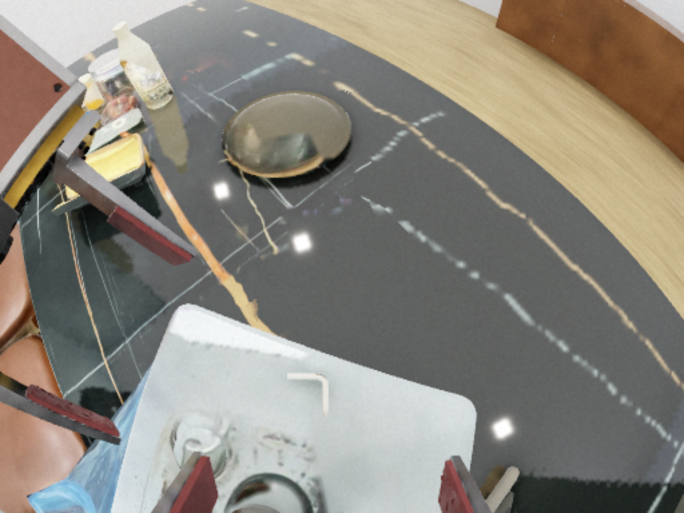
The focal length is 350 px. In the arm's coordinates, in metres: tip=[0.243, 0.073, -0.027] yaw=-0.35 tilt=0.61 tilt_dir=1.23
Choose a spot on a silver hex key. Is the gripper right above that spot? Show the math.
Silver hex key: at (314, 376)
Going straight down, the gripper lands at: (329, 471)
Offset right in the picture ≈ -0.009 m
Offset up in the picture ≈ 0.050 m
Picture right, in the arm's axes = (cos(yaw), sin(yaw)) = (cos(-0.35), sin(-0.35)) = (0.939, -0.343)
Picture up, in the arm's axes = (-sin(yaw), cos(yaw)) = (0.343, 0.939)
Move = offset right × picture right + offset up × picture up = -0.009 × (0.939, -0.343) + 0.050 × (0.343, 0.939) = (0.009, 0.050) m
Target = tip + move = (0.243, 0.073) + (0.009, 0.050) = (0.252, 0.123) m
Length of the move = √(0.009² + 0.050²) = 0.051 m
Lined up (within 0.02 m)? 0.051 ≥ 0.02, so no
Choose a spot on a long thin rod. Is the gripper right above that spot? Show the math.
Long thin rod: at (498, 497)
Going straight down, the gripper lands at: (329, 471)
Offset right in the picture ≈ 0.165 m
Offset up in the picture ≈ -0.063 m
Picture right, in the arm's axes = (cos(yaw), sin(yaw)) = (cos(-0.35), sin(-0.35)) = (0.939, -0.343)
Picture up, in the arm's axes = (-sin(yaw), cos(yaw)) = (0.343, 0.939)
Move = offset right × picture right + offset up × picture up = 0.165 × (0.939, -0.343) + (-0.063) × (0.343, 0.939) = (0.133, -0.116) m
Target = tip + move = (0.243, 0.073) + (0.133, -0.116) = (0.376, -0.043) m
Length of the move = √(0.133² + (-0.116)²) = 0.176 m
Lined up (within 0.02 m)? 0.176 ≥ 0.02, so no
